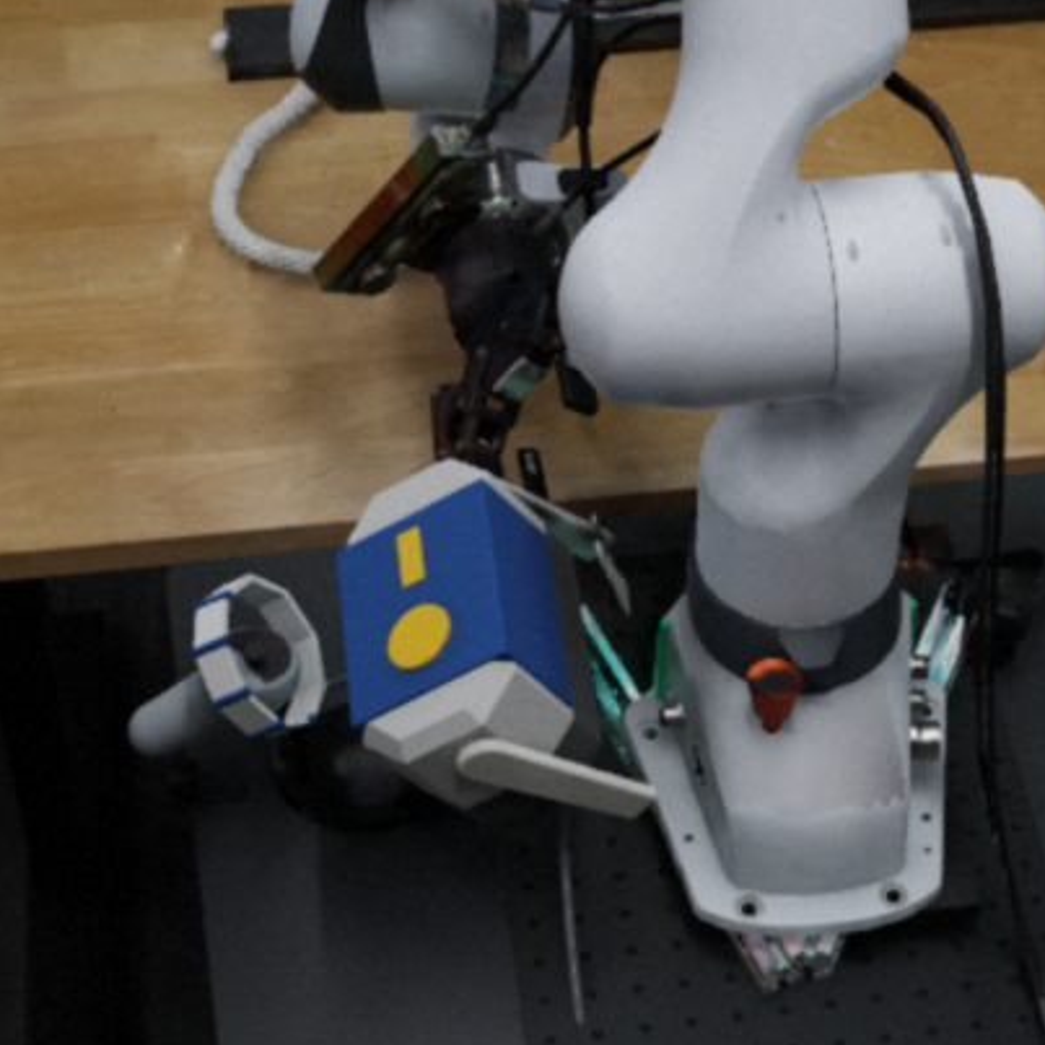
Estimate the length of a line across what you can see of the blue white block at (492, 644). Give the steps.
Physical size ≈ 19.1 cm
Edge pixels: (476, 467), (509, 826)
Size in the image = √((509 - 476)² + (826 - 467)²) = 361 px
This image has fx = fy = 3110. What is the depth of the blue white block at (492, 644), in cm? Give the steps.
Depth = focal length · physical size / size in the image = 3110 · 19.1 / 361 = 164.5 cm
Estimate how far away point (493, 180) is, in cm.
188.3
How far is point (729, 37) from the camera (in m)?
1.50
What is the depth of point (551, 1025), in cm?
166.5
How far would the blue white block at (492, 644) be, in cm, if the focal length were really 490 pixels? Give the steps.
Depth = focal length · physical size / size in the image = 490 · 19.1 / 361 = 25.9 cm
